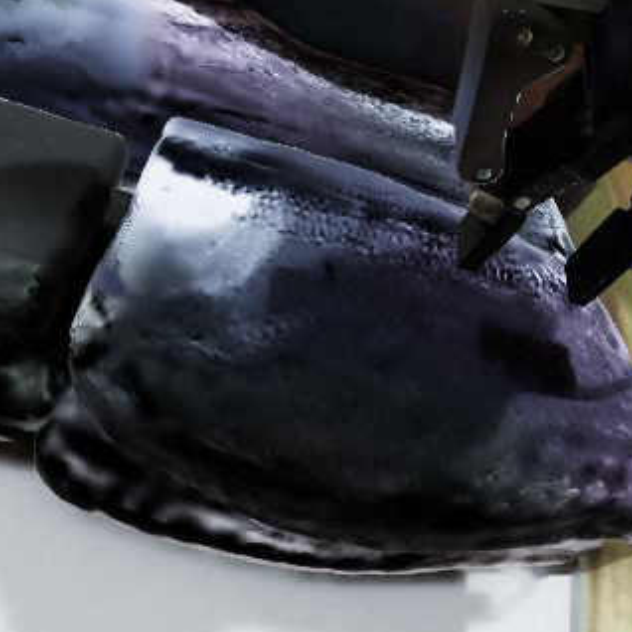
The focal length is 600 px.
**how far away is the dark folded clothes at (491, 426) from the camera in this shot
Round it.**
~24 centimetres.

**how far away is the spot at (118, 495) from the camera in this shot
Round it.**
~23 centimetres.

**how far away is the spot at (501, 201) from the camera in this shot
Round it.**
~19 centimetres.

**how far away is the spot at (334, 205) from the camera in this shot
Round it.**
~28 centimetres.

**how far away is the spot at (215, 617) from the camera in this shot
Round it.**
~24 centimetres.

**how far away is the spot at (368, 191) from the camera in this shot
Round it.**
~30 centimetres.

